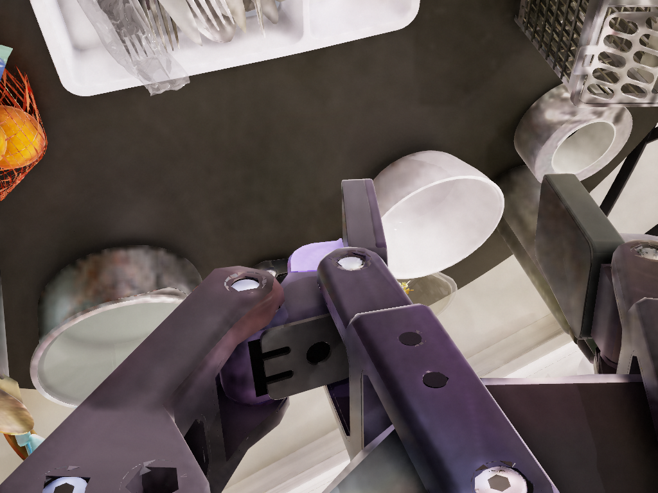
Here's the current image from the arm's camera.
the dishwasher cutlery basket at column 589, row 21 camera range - 57.5 cm
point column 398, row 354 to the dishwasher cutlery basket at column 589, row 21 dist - 55.3 cm
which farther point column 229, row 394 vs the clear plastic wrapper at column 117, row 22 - the clear plastic wrapper at column 117, row 22
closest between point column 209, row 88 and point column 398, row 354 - point column 398, row 354
